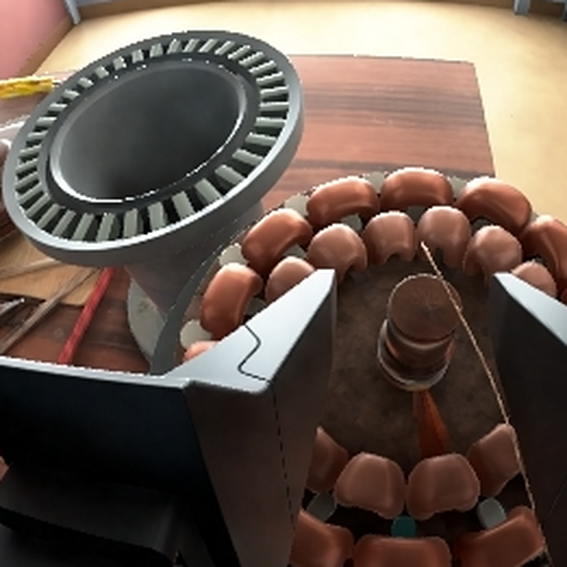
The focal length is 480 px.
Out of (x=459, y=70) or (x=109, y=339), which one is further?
(x=459, y=70)

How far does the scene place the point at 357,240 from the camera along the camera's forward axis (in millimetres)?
128

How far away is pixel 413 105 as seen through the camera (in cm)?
44.8

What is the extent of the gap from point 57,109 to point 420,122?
33.1 cm

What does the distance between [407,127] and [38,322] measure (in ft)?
1.250

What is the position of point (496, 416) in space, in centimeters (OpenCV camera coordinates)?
(5.1, 3.3, 10.7)

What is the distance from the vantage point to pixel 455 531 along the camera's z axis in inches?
3.75

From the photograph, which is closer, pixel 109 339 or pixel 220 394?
pixel 220 394

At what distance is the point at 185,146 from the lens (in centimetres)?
29.0

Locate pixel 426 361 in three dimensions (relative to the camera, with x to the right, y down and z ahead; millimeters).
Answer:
(31, 17, 100)

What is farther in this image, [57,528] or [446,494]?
[446,494]

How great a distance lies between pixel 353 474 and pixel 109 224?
0.138m

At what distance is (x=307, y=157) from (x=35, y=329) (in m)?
0.285

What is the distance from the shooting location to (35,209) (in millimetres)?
198

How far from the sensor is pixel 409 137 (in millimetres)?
425

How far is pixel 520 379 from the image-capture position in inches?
3.28

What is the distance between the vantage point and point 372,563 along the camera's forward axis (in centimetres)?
8.9
